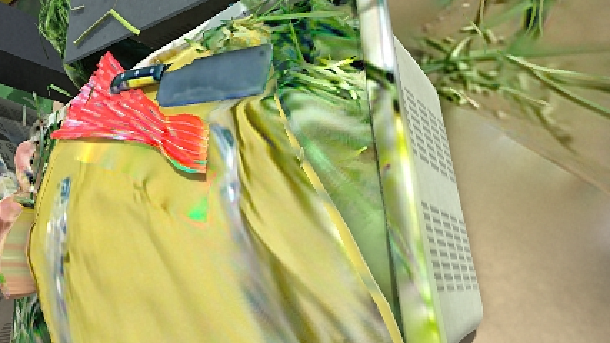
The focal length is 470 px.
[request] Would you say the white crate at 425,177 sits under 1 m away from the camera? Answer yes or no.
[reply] yes
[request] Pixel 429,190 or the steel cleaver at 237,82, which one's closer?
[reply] the steel cleaver at 237,82
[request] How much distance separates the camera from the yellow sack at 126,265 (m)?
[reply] 0.503 m
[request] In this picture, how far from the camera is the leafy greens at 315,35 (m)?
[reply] 0.495 m
